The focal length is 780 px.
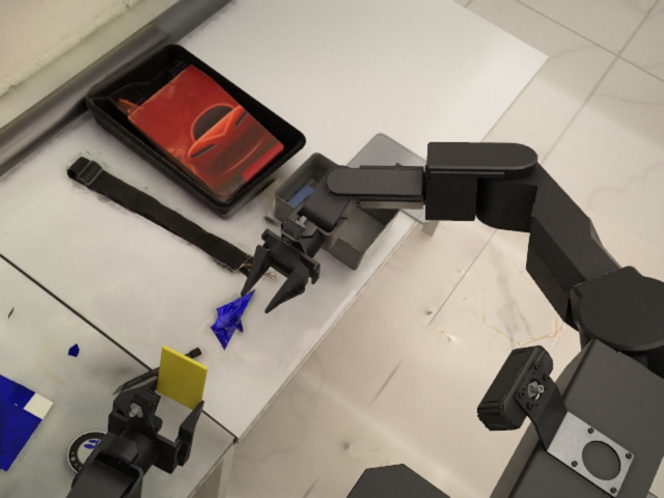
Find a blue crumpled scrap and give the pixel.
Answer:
[222, 324]

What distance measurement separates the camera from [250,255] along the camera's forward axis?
1.398m

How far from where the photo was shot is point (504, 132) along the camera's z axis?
8.927 feet

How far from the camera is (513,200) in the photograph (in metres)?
1.167

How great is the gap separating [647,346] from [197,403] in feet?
1.959

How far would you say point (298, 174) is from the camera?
4.799 feet

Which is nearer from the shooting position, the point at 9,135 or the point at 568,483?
the point at 568,483

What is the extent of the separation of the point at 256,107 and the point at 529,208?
2.004ft

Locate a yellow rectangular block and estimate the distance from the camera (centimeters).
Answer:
(173, 381), 108.9 centimeters

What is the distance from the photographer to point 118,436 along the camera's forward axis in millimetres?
1004

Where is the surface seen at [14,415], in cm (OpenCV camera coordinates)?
(-47.9, 25.1, 117.8)

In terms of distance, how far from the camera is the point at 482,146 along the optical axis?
120.2 cm

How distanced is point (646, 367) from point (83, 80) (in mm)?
1127

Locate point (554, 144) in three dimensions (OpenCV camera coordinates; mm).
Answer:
(776, -364, 2727)

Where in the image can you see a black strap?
(119, 193)

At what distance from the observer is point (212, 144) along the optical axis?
1.452 m

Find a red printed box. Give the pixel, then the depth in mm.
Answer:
(180, 121), 1478 mm

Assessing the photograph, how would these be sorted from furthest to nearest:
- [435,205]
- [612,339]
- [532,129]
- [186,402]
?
1. [532,129]
2. [435,205]
3. [186,402]
4. [612,339]

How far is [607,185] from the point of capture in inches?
104.71

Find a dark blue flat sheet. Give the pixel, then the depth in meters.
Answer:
(21, 395), 1.196 meters

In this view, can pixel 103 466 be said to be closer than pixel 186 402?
Yes

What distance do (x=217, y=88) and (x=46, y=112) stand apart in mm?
324
